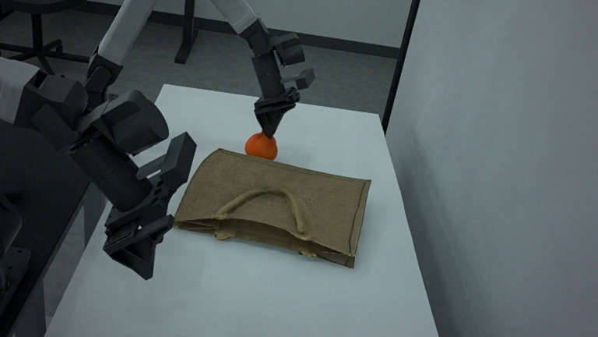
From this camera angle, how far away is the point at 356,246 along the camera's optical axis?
1.226 metres

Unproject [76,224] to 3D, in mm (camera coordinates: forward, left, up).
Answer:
(2396, 875, -219)

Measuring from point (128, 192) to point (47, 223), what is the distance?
387 millimetres

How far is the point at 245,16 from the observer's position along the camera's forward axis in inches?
52.66

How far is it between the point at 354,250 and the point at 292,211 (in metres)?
0.161

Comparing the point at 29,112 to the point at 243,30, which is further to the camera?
the point at 243,30

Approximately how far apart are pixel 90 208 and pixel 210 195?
11.95 inches

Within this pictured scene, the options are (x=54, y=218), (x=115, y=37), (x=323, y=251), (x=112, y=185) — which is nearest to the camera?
(x=112, y=185)

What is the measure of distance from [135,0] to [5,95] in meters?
0.634

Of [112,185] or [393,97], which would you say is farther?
[393,97]

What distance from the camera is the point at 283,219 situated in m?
1.249

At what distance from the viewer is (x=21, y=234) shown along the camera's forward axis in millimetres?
1048

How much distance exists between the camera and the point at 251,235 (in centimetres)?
125.3

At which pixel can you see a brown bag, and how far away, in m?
[242, 184], 1.355 m

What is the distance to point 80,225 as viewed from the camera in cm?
239.6

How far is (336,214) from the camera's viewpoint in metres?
1.299

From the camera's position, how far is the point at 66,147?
1.315 meters

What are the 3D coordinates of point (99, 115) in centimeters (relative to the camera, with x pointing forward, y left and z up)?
(73.4, 24.1, 6.4)
